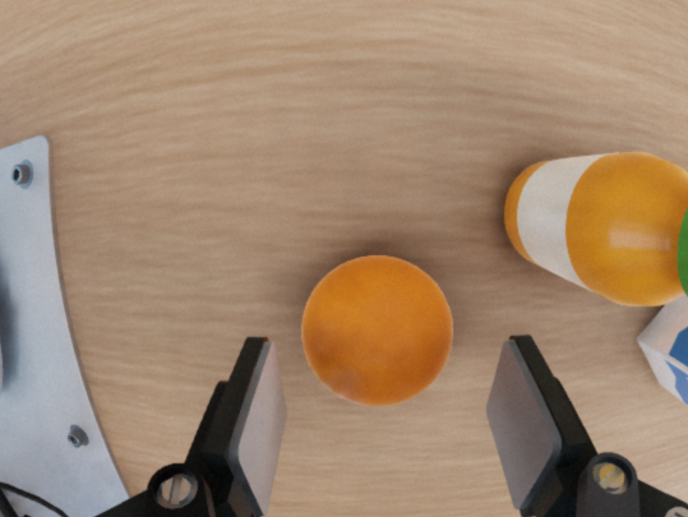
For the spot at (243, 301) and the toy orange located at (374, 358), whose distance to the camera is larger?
spot at (243, 301)
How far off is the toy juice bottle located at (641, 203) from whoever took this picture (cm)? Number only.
6.2
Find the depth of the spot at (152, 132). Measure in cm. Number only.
13.6
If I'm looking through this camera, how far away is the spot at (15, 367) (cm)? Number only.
16.0
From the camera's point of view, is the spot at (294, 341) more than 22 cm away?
no
